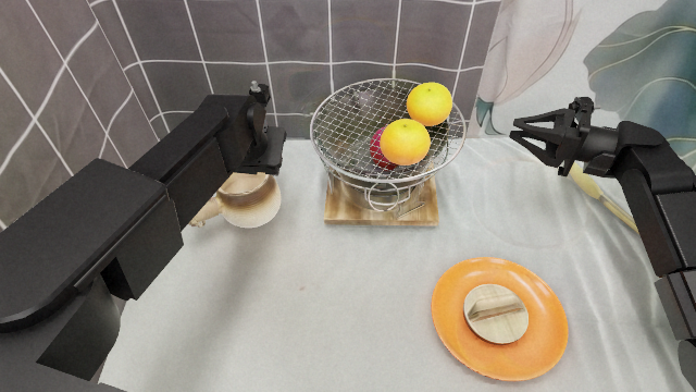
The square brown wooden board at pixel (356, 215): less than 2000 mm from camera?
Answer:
yep
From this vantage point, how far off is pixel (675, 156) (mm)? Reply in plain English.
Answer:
Roughly 594 mm.
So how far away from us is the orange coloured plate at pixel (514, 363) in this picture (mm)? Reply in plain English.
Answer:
Around 613 mm.
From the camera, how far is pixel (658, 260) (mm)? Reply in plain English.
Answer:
I'd say 563 mm.
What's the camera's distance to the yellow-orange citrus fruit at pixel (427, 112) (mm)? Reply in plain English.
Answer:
Roughly 675 mm from the viewpoint.
